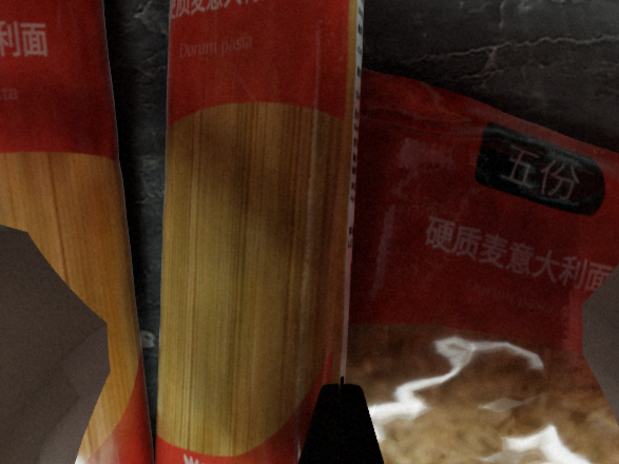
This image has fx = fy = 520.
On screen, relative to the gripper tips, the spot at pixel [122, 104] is higher.
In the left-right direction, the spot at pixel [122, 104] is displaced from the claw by 8.1 cm to the left.
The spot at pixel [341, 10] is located 10.3 cm from the end effector's fingertips.
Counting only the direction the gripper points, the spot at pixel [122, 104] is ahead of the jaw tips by 11.3 cm.
